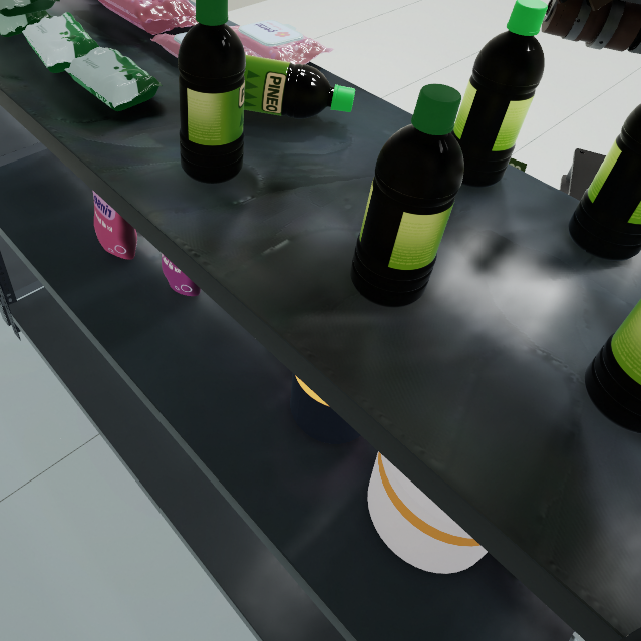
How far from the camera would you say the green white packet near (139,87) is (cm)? 67.9 centimetres
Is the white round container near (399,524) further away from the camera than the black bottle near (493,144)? yep
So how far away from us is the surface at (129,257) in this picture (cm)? 103.7 centimetres
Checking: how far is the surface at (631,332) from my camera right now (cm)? 44.0 centimetres
